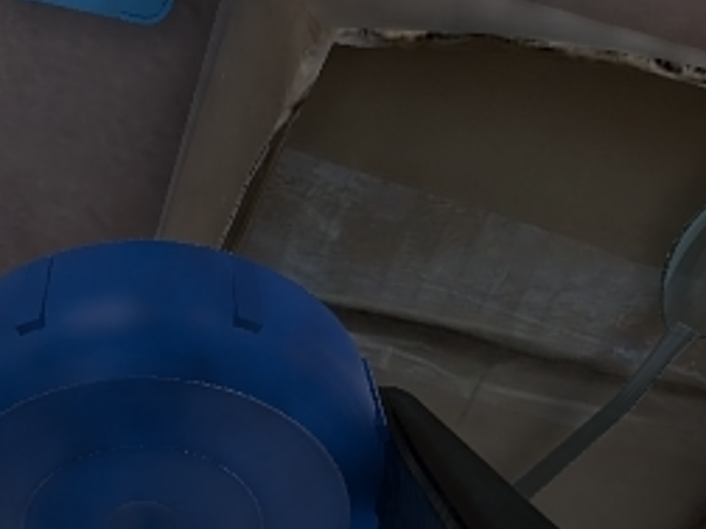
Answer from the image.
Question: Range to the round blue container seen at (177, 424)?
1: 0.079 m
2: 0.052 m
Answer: 1

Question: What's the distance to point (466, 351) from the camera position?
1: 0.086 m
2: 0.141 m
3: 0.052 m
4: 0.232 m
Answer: 4

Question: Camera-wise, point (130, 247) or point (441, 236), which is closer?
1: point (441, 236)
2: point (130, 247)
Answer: 2

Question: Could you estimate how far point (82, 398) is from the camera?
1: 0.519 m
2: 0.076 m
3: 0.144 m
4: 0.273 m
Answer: 2

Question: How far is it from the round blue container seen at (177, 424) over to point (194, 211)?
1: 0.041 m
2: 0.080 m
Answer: 2

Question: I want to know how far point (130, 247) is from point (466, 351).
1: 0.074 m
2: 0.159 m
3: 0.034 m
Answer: 2

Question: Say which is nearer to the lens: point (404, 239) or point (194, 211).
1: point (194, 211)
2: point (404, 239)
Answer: 1

